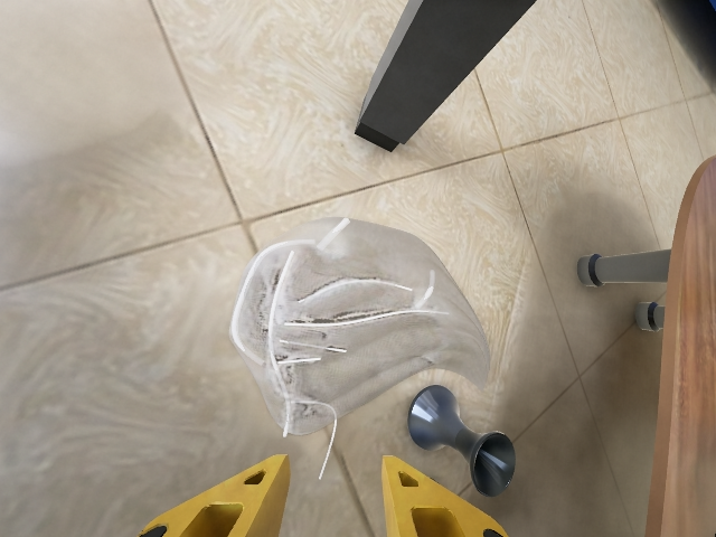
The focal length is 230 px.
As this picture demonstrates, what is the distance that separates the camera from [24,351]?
0.410 ft

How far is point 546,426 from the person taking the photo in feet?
0.85

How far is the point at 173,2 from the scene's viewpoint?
0.16 metres

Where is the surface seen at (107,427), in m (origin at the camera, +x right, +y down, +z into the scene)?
(-0.143, 0.091, 0.134)

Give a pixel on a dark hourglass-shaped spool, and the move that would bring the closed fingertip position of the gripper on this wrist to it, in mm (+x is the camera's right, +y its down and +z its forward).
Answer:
[433, 405], offset (72, 43, 110)

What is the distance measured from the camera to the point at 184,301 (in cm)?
15.2

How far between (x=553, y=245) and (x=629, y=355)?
208mm

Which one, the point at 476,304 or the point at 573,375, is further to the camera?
the point at 573,375

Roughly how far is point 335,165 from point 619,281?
348 millimetres

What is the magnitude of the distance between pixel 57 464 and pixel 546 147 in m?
0.51

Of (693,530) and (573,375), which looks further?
(573,375)

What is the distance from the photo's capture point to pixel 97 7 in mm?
148

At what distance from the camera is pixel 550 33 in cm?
32.4

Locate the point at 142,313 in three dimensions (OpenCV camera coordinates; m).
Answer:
(-0.132, 0.028, 0.144)

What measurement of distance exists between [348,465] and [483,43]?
0.925 feet

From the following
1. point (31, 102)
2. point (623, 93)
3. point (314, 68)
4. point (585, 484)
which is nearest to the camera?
point (31, 102)

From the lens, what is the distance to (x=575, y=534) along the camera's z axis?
260 millimetres

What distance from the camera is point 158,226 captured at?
15.0 cm
